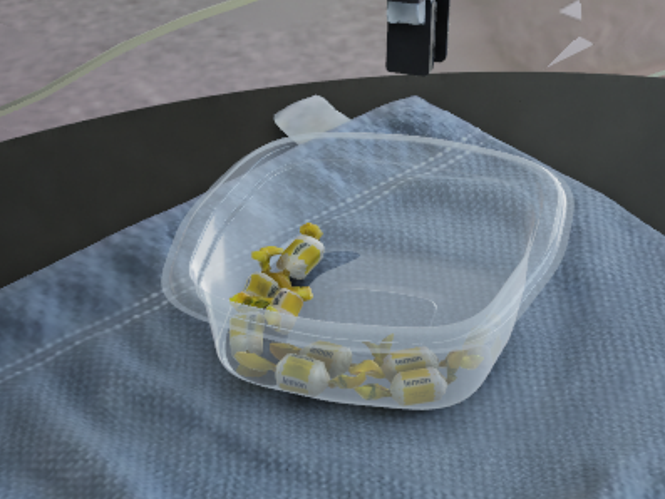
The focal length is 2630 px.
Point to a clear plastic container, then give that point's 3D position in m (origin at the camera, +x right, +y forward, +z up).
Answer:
(409,288), at (0.037, 1.261, -0.019)

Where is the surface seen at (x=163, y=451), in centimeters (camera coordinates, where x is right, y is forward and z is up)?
(-7.5, 116.8, -9.0)

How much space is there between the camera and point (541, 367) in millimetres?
1207

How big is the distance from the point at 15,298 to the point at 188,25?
1.771 metres

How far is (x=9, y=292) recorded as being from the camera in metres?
1.276

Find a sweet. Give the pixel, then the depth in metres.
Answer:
(307, 260), 1.265 metres

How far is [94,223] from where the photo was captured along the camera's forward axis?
1330 mm

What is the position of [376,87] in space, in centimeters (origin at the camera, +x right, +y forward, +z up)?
(2.4, 142.6, 8.7)

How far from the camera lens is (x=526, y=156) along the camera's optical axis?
1.351 meters

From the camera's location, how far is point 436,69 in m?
2.899

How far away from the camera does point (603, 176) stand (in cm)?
134.0

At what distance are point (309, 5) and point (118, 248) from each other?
1.762 m

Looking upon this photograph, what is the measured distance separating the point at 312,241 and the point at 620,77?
237 millimetres

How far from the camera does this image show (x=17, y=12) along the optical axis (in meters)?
3.069

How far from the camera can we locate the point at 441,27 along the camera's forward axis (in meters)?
1.249
